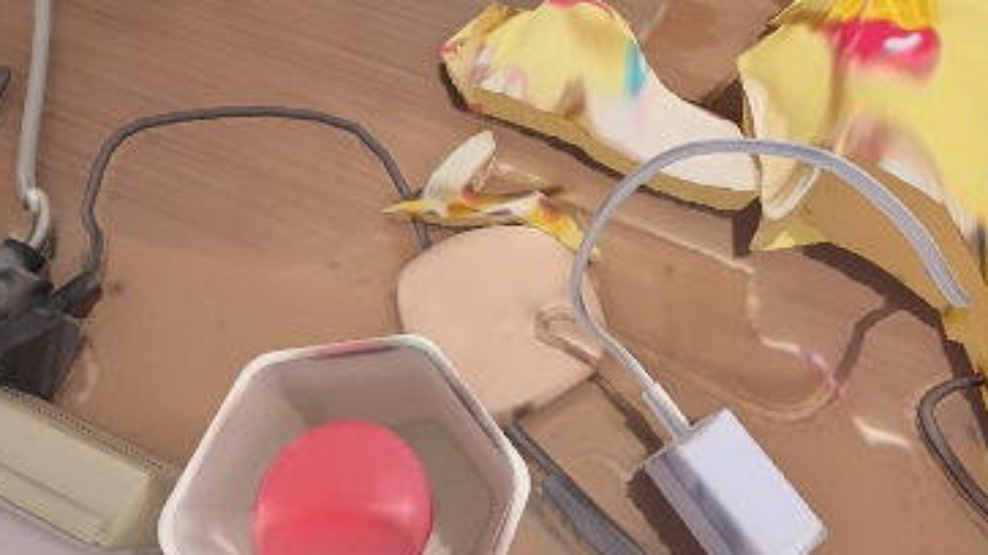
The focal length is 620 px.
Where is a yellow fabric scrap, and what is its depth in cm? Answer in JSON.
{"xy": [627, 121], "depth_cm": 26.5}
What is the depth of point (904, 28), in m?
0.220
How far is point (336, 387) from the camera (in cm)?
18.5
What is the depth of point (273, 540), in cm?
16.4
